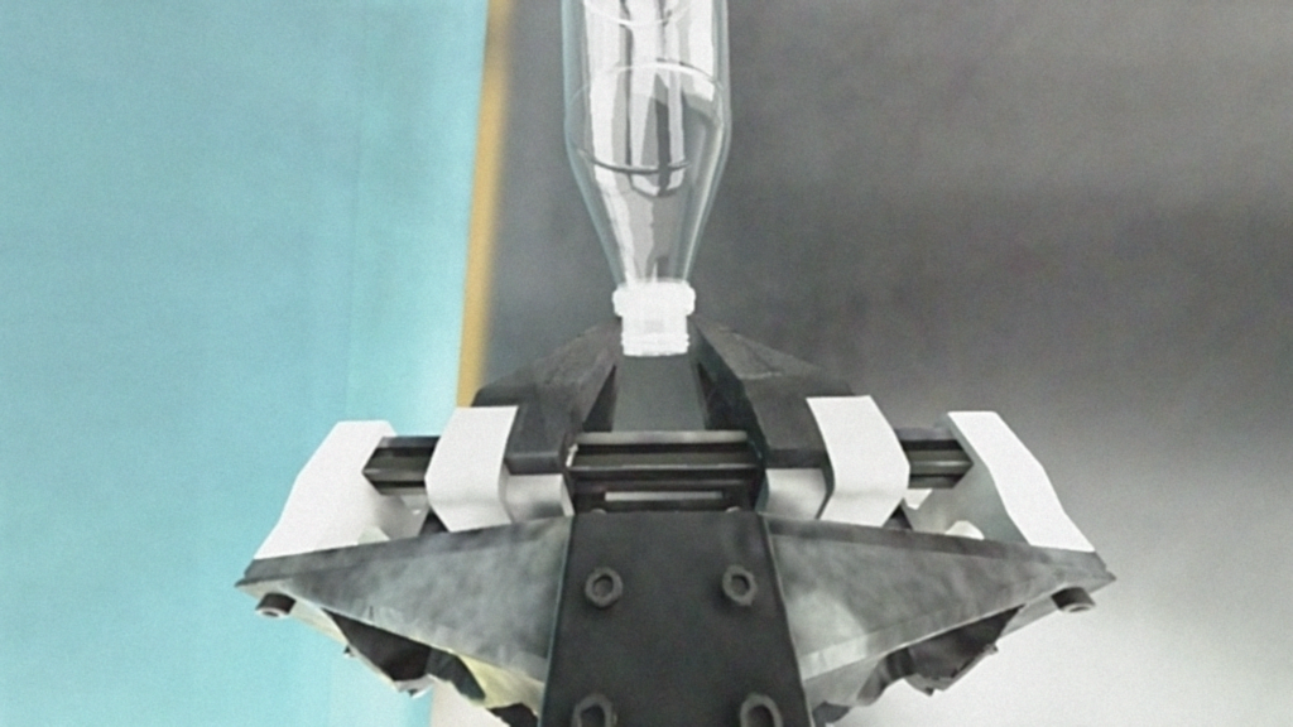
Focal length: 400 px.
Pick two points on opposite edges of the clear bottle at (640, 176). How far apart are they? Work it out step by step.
Physical size ≈ 5.5 cm
Endpoints: (576, 178), (722, 174)
Apparent size = √((722 − 576)² + (178 − 174)²) = 146 px
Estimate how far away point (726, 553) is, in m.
0.051
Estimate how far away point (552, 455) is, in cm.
7.7
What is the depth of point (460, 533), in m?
0.064
